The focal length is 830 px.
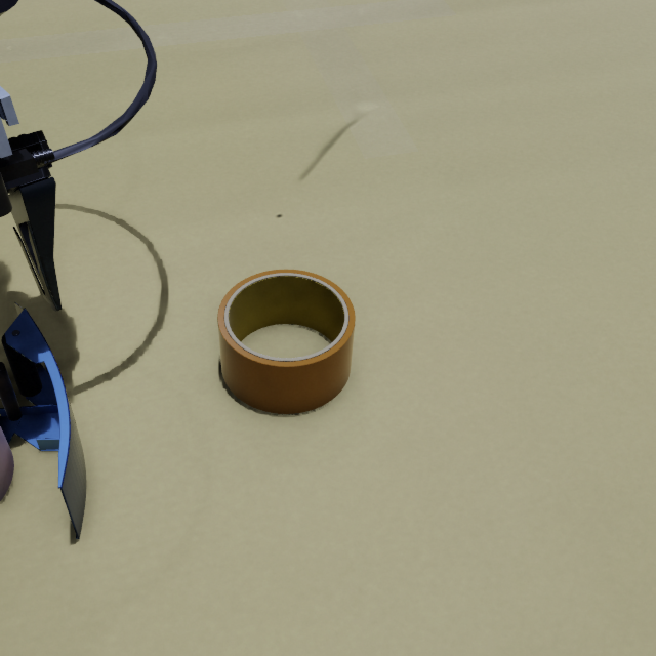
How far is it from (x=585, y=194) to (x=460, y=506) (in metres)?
0.354

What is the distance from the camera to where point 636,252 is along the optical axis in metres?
0.681

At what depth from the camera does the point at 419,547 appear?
1.594 ft

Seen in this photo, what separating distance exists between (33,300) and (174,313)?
0.106m

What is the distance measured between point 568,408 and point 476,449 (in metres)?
0.076

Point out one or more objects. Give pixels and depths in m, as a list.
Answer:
- brown tape roll (272, 300): 0.588 m
- blue curved panel (37, 420): 0.536 m

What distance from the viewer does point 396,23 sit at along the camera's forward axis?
37.31 inches

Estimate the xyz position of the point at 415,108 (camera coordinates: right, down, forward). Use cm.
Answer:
(8.7, -21.8, 82.2)

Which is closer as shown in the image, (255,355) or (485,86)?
(255,355)

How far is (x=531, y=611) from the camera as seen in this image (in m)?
0.461

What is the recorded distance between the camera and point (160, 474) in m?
0.514

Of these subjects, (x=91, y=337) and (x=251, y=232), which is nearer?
(x=91, y=337)

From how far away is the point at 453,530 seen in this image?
1.623 feet

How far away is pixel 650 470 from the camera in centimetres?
53.1

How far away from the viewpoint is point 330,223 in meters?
0.691

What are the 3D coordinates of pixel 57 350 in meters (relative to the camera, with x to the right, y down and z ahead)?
(-0.189, 0.015, 0.582)

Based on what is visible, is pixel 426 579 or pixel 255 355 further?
pixel 255 355

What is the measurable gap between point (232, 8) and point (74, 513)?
68.0 centimetres
